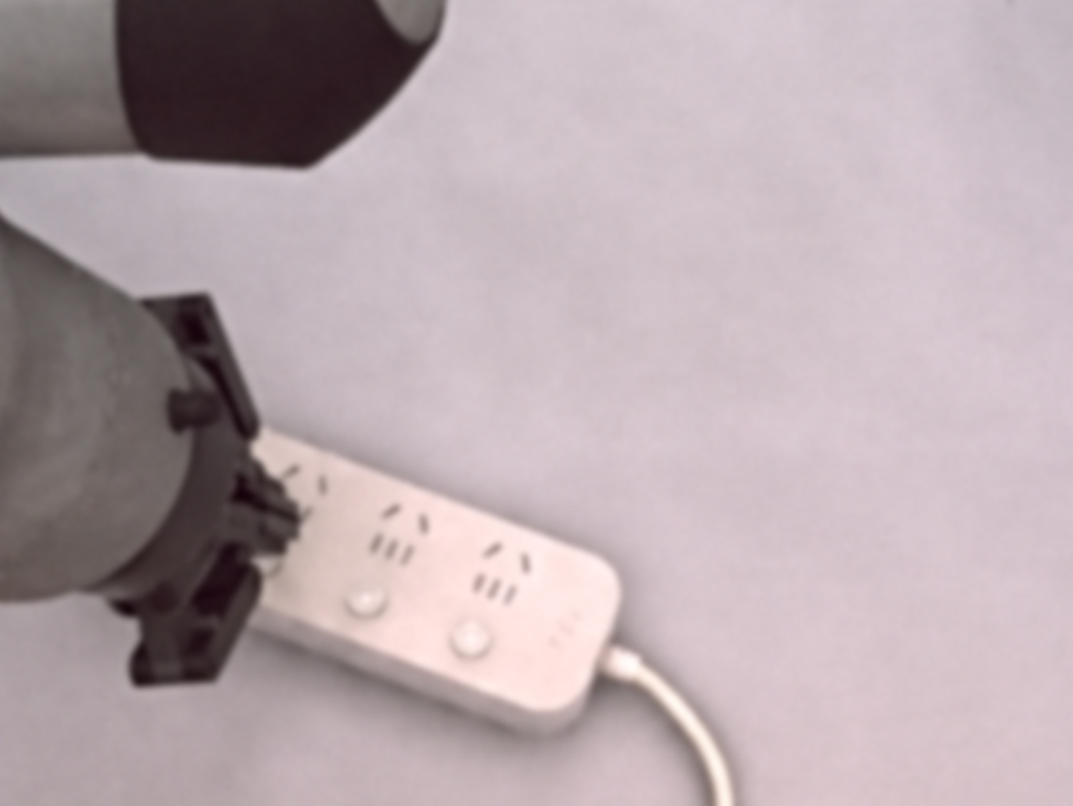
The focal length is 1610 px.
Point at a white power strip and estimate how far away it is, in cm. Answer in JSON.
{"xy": [393, 551], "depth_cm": 61.6}
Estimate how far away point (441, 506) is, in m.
0.627
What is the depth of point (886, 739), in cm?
64.4
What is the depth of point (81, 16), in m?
0.293
